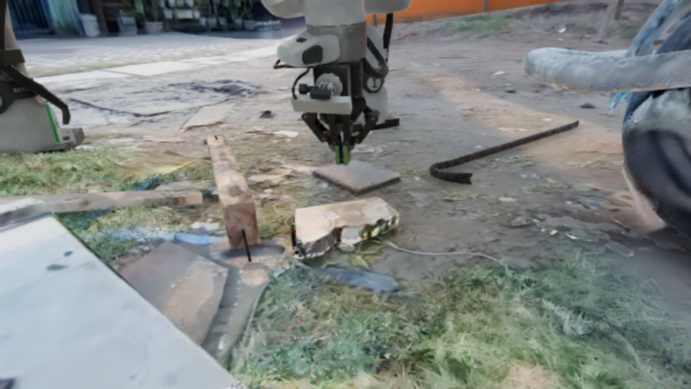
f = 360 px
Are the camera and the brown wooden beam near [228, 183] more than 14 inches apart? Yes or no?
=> yes
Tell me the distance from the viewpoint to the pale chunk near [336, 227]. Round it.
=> 17 inches
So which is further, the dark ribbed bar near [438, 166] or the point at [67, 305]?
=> the dark ribbed bar near [438, 166]
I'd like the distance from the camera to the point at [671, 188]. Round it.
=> 16 inches
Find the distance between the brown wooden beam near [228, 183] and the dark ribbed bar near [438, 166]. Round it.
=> 16 inches
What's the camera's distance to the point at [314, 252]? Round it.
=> 16 inches
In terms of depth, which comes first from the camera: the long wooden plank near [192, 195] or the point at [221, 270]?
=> the point at [221, 270]
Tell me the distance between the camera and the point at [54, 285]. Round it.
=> 11 inches
